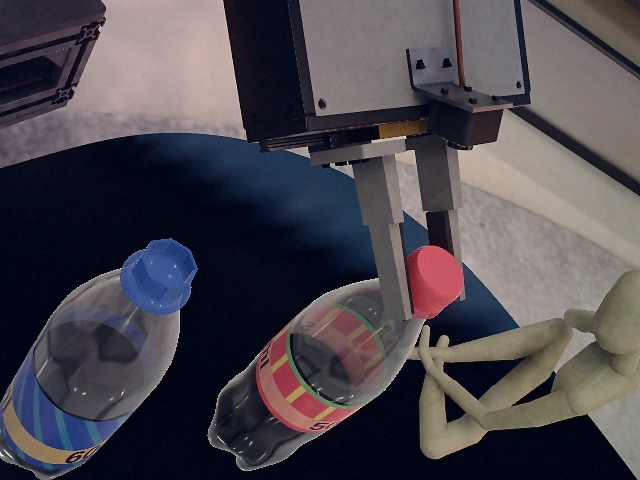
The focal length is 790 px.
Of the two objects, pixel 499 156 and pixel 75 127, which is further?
pixel 499 156

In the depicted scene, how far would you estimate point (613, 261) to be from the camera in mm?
1641

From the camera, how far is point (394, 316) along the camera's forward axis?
1.225ft

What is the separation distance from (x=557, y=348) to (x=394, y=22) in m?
0.418

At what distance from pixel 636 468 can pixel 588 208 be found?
58.9 cm

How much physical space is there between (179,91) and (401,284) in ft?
3.186

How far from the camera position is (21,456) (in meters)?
0.441

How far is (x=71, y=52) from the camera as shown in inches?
29.10

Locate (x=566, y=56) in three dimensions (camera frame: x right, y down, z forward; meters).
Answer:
(0.510, -0.380, 1.625)

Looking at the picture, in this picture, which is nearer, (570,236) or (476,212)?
(476,212)

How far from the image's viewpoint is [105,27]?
49.37 inches

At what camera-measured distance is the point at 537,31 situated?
5.241 feet

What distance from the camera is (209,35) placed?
137.1cm

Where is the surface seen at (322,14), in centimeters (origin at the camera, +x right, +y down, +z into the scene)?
(0.1, -9.1, 31.8)

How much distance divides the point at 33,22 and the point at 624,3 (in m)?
1.473

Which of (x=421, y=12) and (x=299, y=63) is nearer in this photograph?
(x=299, y=63)

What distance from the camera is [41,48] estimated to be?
69.9 cm
